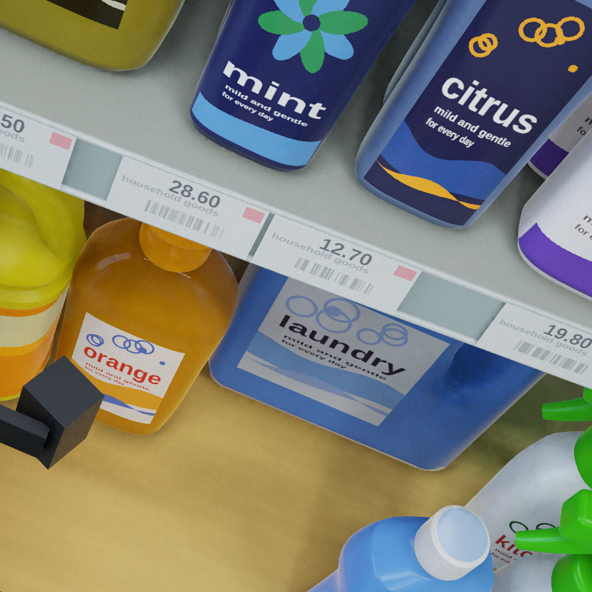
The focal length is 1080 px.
lens-to-navy bottle at (x=260, y=80) distance = 34.1 cm
the spot at pixel (x=333, y=369) compared to the spot at pixel (x=153, y=24), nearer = the spot at pixel (x=153, y=24)
camera range to the spot at pixel (x=472, y=244) = 38.9 cm
